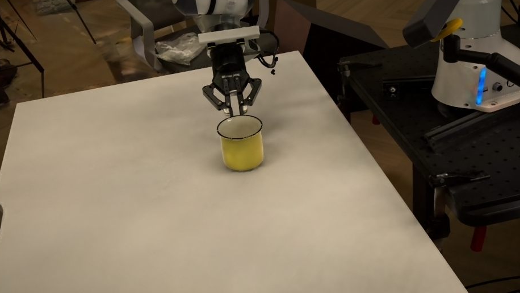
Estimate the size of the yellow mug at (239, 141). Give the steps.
Real size: about 12.2 cm
Opposite edges: (239, 115), (240, 170)
Apparent size = sqrt((240 - 239)^2 + (170 - 115)^2) = 55 px
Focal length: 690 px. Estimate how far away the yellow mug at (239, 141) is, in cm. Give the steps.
Depth = focal length * real size / apparent size = 690 * 12.2 / 55 = 153.1 cm
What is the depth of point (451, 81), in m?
1.365
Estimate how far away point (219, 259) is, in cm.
121.7
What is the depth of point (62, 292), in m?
1.194
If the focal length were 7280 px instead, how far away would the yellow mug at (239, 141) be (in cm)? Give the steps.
Depth = focal length * real size / apparent size = 7280 * 12.2 / 55 = 1614.8 cm
